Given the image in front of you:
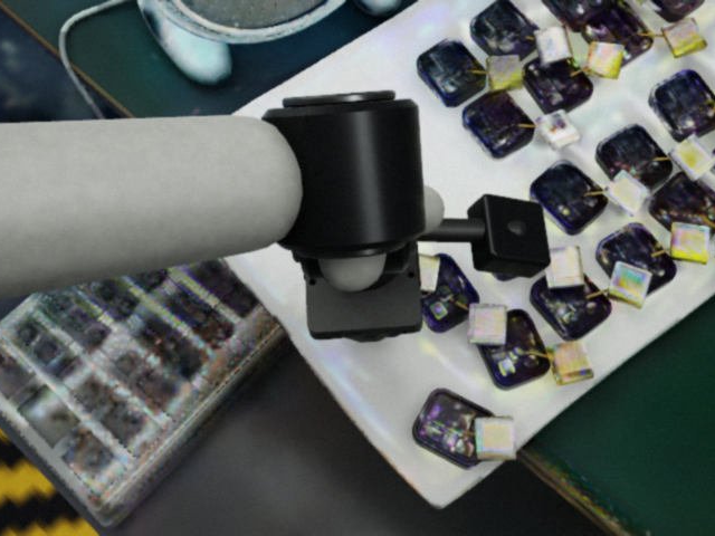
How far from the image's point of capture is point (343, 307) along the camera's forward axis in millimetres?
524

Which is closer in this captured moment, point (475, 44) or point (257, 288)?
point (257, 288)

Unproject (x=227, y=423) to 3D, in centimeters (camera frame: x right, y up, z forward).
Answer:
(-19.4, -23.3, 138.1)

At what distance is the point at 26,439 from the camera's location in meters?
1.359

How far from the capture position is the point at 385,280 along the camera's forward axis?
1.720 ft

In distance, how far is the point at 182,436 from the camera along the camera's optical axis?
1.330m

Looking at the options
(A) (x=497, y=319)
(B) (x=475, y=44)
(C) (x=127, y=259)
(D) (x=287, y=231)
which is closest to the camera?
(C) (x=127, y=259)

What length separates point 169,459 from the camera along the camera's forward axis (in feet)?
4.384

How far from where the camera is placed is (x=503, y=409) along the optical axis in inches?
23.96

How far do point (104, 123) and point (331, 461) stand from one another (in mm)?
1074

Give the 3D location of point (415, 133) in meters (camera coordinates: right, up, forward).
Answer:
(0.023, 0.053, 0.364)

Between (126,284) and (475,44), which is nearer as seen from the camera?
(475,44)

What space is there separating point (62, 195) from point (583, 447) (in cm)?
41.0

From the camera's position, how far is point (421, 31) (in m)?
0.730

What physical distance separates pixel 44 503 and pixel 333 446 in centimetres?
42.6

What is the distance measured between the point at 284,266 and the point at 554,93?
0.782ft

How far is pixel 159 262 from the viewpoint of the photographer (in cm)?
33.8
